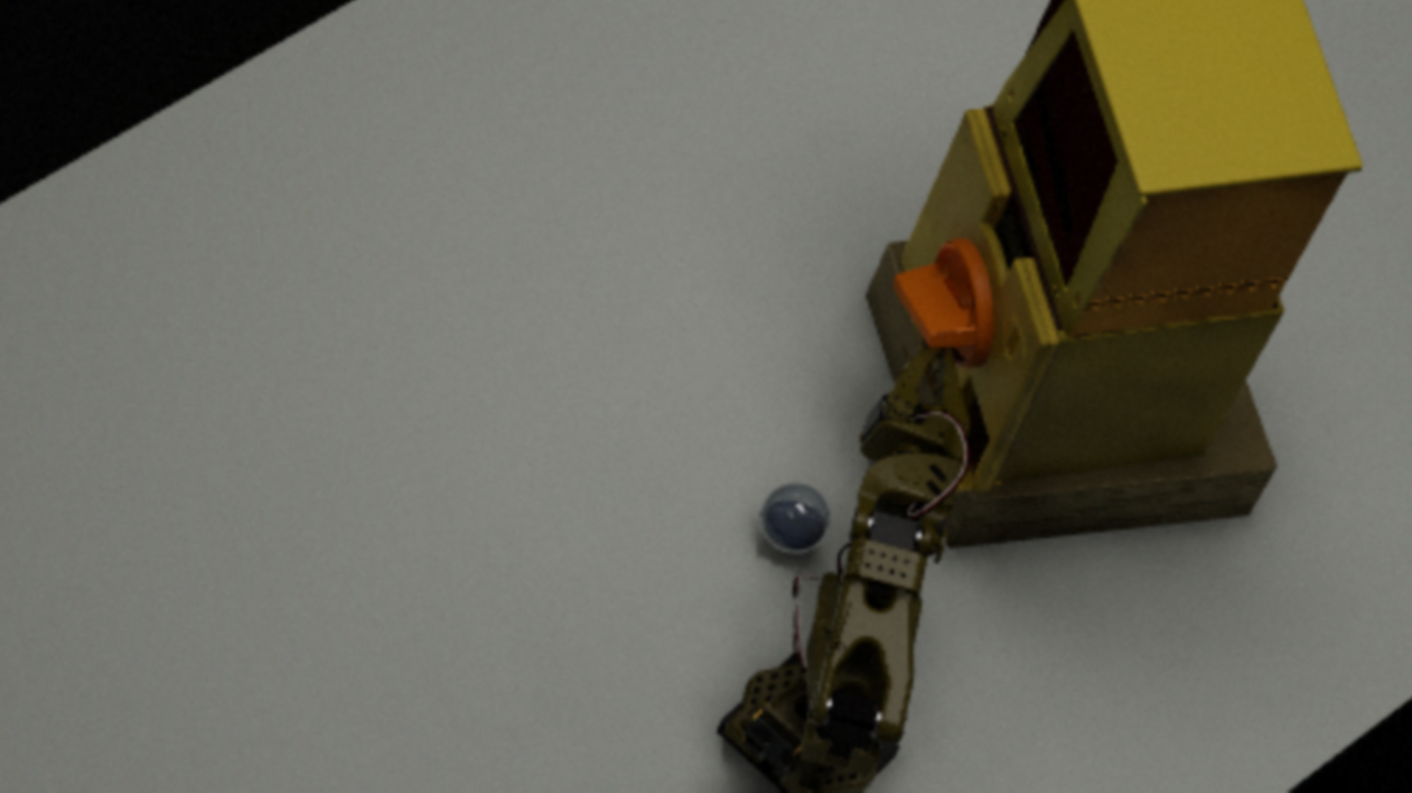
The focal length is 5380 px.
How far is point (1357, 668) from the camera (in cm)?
388.2
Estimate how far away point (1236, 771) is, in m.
3.81
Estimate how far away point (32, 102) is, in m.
4.76
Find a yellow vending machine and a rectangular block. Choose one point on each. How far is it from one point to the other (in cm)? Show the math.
Yellow vending machine: pixel (1046, 261), depth ≈ 366.1 cm
Rectangular block: pixel (1175, 491), depth ≈ 386.2 cm
Offset in the image plane ≈ 19.4 cm
Depth offset = 386.2 − 366.1 = 20.1 cm
Distance = √(offset in the image plane² + depth offset²) = √(19.4² + 20.1²) = 27.9 cm
